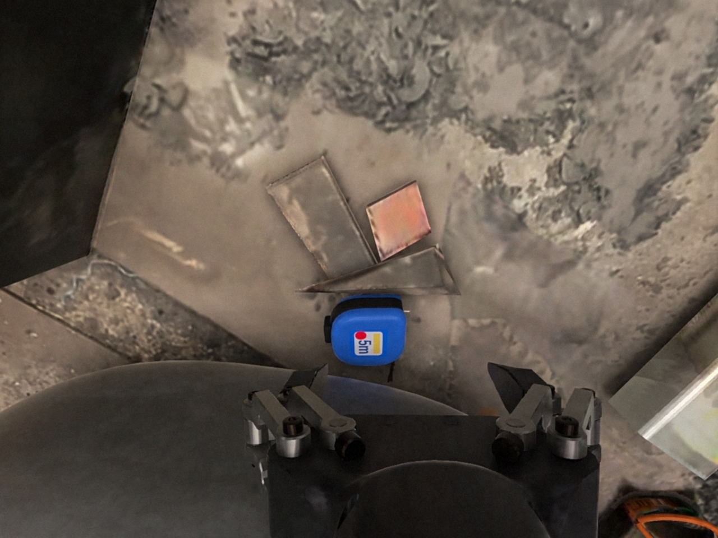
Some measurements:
Prompt: Q: in the tool frame, how should the end effector translate to align with the small steel bar, in inches? Round it. Reply in plain English.
Response: Translate 2 in to the left and 3 in up.

Prompt: how to center the jaws on pixel (87, 21)? left or right, up or down, how much
I need it in inches. Round it. Reply in plain English.
Response: 7 in to the left and 8 in up in the gripper's own frame.

Prompt: How far are the pincers' tips from the blue tape measure, in inches? Round it. Reply in plain English.
Response: Distance is 4 in.

Prompt: How long is a straight line from the fingertips to the small triangular offcut at pixel (435, 277), in inches? Round it. Reply in plain English.
Response: I'd put it at 4 in.

Prompt: lateral offset of pixel (626, 534) from the gripper fingers, in inches? Round it. Reply in plain English.
Response: I'd say 9 in to the right.

Prompt: how far do I still have to push forward to be even with pixel (626, 534)
I need it in inches. Round it. Reply in plain English.
Response: Roughly 6 in.

Prompt: Would you say the pink square plate at pixel (405, 217) is less than 3 in from the gripper's fingertips?
Response: No

Prompt: How much space is there between your fingertips and pixel (358, 360), in inches? Round it. Reply in plain English.
Response: The gap is 4 in.

